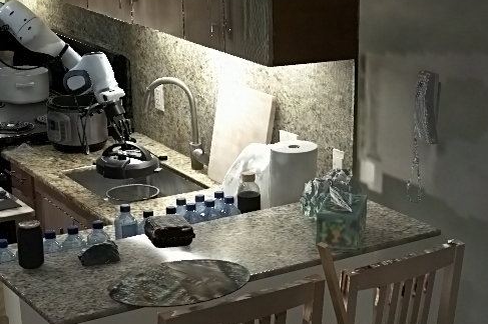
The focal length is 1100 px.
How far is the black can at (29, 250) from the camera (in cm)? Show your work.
Physical size ~ 13.2 cm
Edges: (28, 220), (31, 268)
Size in pixels = sqrt((31 - 28)**2 + (268 - 220)**2) = 48 px
Depth = focal length * physical size / size in pixels = 1100 * 13.2 / 48 = 302.5 cm
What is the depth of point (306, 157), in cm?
351.4
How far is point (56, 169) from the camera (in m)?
4.303
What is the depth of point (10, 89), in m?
5.010
